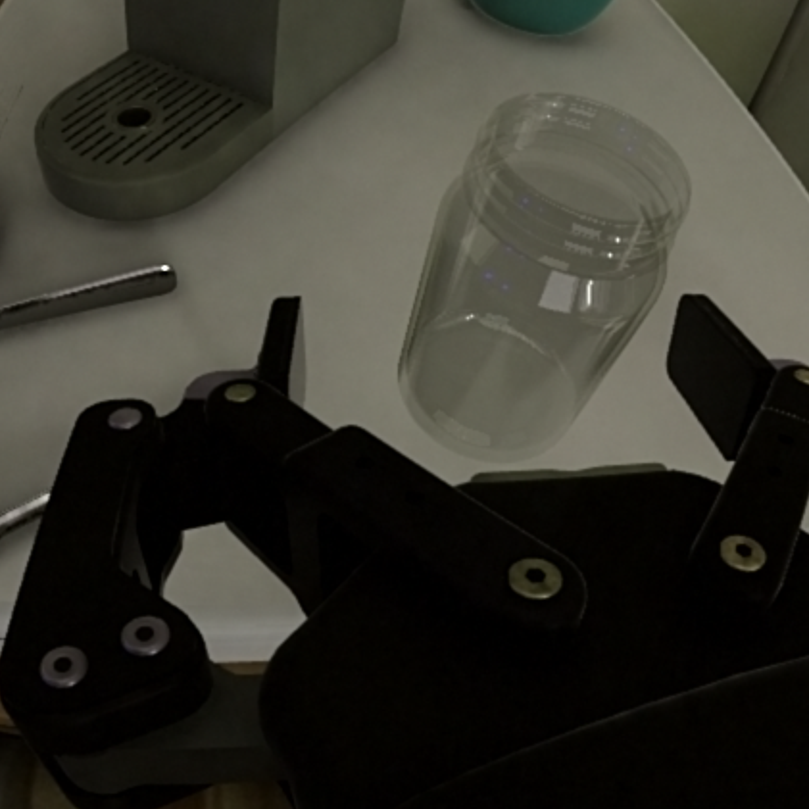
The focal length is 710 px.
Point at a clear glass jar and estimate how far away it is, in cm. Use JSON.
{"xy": [537, 302], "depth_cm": 20.2}
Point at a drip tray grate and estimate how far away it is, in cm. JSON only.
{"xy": [145, 129], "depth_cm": 33.9}
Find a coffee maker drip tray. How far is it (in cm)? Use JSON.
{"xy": [200, 173], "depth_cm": 33.3}
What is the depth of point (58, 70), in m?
0.414
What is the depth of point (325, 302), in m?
0.318
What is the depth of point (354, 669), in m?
0.066
